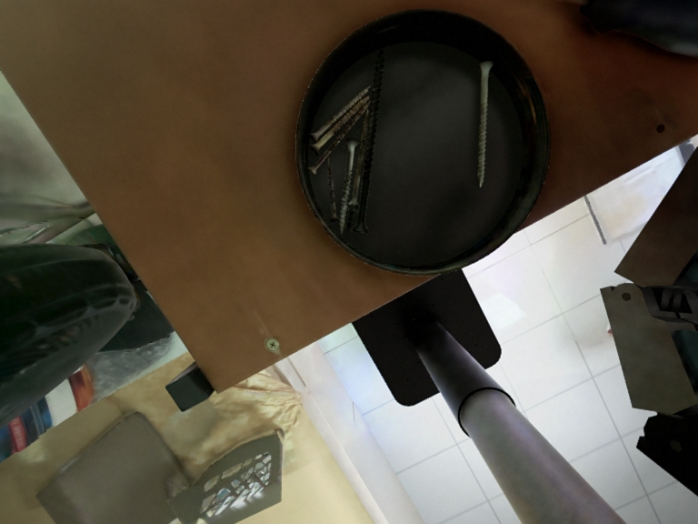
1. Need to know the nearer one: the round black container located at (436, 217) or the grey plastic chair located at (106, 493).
the round black container
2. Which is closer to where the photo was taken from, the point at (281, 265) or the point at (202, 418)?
the point at (281, 265)
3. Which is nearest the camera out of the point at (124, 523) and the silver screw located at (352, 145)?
the silver screw located at (352, 145)
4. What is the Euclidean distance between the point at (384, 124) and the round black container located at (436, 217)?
~0.057 metres
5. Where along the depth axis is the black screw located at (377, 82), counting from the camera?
~0.129 metres
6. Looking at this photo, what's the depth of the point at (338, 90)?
~0.133 metres
